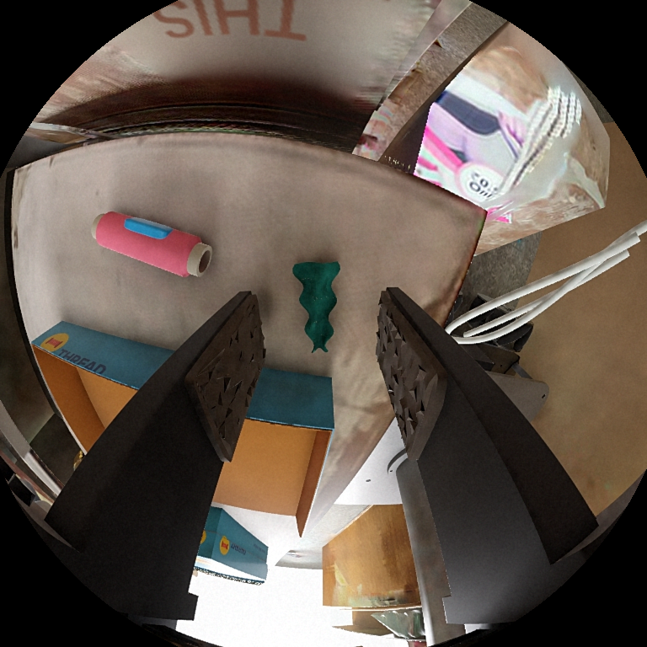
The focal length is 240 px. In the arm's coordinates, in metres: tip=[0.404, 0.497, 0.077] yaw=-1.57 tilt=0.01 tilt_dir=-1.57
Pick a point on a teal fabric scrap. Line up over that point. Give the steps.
Teal fabric scrap: pixel (323, 304)
Going straight down, the gripper lands at: (319, 307)
Gap right in the image ≈ 0.002 m
Gap up in the image ≈ 0.001 m
Image right, in the arm's axes = (cos(yaw), sin(yaw)) = (cos(-1.57), sin(-1.57)) = (0.001, -1.000)
Image up, in the arm's axes = (-sin(yaw), cos(yaw)) = (1.000, 0.001)
Move = gap right × image right + gap up × image up = 0.002 × (0.001, -1.000) + 0.001 × (1.000, 0.001) = (0.001, -0.002) m
Goal = tip + move = (0.404, 0.497) + (0.001, -0.002) = (0.405, 0.495) m
Distance to move = √(0.001² + (-0.002)²) = 0.002 m
Lined up before moving (within 0.02 m)? 0.002 < 0.02, so yes
